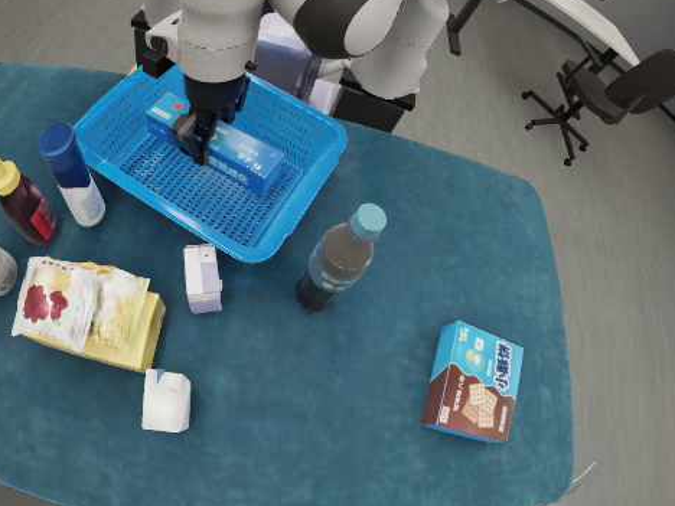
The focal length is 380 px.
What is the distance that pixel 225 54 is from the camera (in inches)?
13.13

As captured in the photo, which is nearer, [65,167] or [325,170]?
[65,167]

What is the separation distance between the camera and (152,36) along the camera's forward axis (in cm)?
34.3

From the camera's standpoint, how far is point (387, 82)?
0.728m

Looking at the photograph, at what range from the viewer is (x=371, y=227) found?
1.125 ft

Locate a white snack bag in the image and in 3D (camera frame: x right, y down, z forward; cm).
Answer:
[45,289], at (-30.7, 3.6, 31.9)

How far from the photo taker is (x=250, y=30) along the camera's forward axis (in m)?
0.330

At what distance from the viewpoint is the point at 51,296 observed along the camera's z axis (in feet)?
1.038

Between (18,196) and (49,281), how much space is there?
0.141 m

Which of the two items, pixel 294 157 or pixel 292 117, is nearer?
pixel 292 117

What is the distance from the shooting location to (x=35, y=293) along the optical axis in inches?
12.40

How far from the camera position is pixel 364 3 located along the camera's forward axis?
0.909 feet

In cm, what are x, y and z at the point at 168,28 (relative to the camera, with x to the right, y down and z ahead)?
(-19.3, -24.3, 34.3)

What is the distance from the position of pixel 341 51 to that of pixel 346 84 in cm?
47.0

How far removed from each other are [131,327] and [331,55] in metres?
0.353

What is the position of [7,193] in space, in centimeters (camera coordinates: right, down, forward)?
(-40.5, -7.1, 34.2)

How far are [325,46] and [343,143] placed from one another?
238 millimetres

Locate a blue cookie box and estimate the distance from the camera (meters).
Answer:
(250, 153), 0.500 meters

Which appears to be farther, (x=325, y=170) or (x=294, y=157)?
(x=294, y=157)
